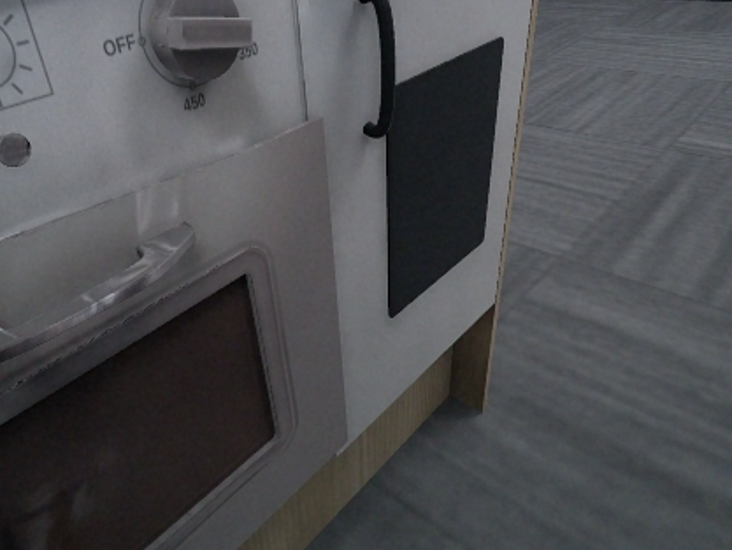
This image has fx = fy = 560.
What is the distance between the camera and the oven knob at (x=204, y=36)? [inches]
9.3 inches
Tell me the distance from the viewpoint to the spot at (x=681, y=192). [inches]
51.8 inches
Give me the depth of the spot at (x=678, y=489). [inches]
28.0 inches
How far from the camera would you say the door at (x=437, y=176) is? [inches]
18.9 inches
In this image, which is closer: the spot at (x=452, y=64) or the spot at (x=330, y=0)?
the spot at (x=330, y=0)
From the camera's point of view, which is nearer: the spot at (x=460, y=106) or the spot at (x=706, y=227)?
the spot at (x=460, y=106)
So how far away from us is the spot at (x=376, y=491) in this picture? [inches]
27.9 inches
